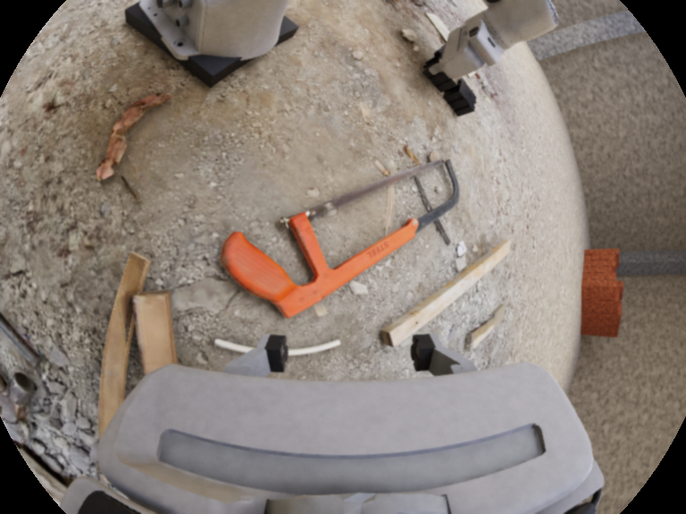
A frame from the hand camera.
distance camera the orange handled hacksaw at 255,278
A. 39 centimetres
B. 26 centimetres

B

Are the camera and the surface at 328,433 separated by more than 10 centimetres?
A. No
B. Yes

A

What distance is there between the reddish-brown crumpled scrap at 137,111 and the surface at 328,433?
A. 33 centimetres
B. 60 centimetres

A

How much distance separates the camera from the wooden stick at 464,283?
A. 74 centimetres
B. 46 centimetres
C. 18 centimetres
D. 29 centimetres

B

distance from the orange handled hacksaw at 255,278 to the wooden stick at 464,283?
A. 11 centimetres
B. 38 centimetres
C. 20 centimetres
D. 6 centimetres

B

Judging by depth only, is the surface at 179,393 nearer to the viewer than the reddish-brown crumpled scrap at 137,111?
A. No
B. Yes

B

